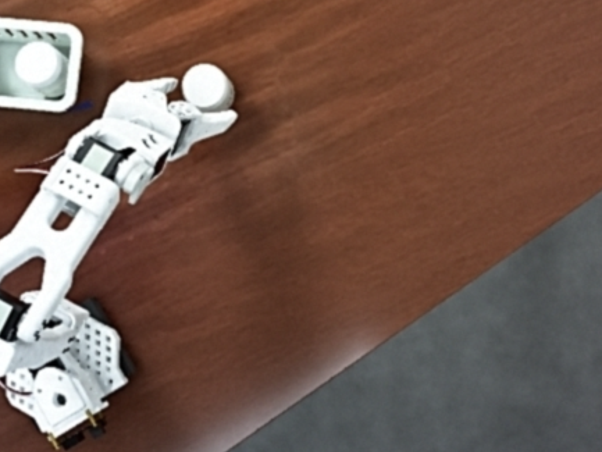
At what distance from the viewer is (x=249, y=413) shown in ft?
3.642

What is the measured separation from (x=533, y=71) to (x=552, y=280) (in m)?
0.829

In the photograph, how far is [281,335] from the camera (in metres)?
1.110

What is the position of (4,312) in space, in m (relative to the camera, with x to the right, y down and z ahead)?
(-0.211, 0.061, 0.858)

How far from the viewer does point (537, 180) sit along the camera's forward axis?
1098 millimetres

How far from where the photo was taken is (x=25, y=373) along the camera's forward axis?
1.047m

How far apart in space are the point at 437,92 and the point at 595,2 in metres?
0.171

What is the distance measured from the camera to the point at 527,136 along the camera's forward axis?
109.9cm

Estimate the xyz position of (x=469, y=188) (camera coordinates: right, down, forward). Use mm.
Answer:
(156, -35, 1102)

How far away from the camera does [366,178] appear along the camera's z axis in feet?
3.633

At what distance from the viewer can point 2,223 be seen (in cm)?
112.7

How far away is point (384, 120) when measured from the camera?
1107 mm

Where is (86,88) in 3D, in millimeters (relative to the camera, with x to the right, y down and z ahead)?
(-204, -131, 1125)

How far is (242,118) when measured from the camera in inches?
43.91
